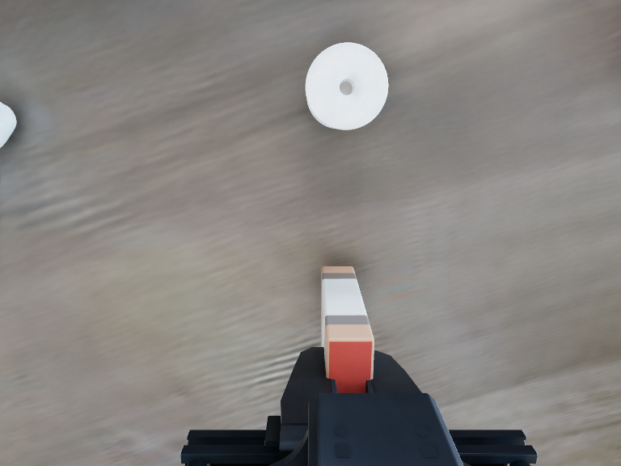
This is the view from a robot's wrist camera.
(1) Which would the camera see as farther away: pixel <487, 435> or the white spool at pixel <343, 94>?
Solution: The white spool at pixel <343, 94>.
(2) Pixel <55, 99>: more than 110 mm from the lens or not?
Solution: Yes.
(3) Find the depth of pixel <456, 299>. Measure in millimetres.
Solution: Approx. 220 mm.
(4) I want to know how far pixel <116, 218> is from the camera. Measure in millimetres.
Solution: Approx. 210 mm.
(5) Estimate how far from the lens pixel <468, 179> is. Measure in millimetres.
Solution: Approx. 204 mm.
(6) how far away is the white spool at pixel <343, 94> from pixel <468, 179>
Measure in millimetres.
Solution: Approx. 88 mm.
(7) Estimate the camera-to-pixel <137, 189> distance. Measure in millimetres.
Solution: Approx. 206 mm.
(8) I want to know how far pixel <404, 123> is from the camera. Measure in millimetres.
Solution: Approx. 198 mm.
